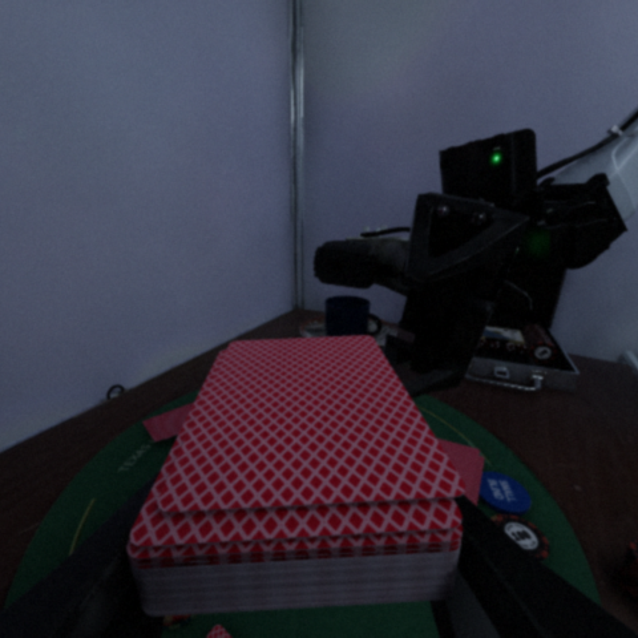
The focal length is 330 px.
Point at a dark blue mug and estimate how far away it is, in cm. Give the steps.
Pixel: (350, 322)
Edges: (324, 315), (376, 315)
Size in pixels = 376 - 324 = 52 px
True size ~ 9.8 cm
Depth = focal length * true size / size in pixels = 330 * 9.8 / 52 = 62.2 cm
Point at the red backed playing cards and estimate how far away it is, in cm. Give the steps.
Pixel: (281, 581)
Edges: (137, 589), (455, 571)
Size in pixels = sqrt((455 - 137)**2 + (589 - 571)**2) = 319 px
True size ~ 5.9 cm
Depth = focal length * true size / size in pixels = 330 * 5.9 / 319 = 6.1 cm
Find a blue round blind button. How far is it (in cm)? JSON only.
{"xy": [504, 487], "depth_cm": 33.2}
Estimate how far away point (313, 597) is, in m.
0.064
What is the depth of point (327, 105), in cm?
80.4
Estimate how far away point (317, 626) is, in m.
0.229
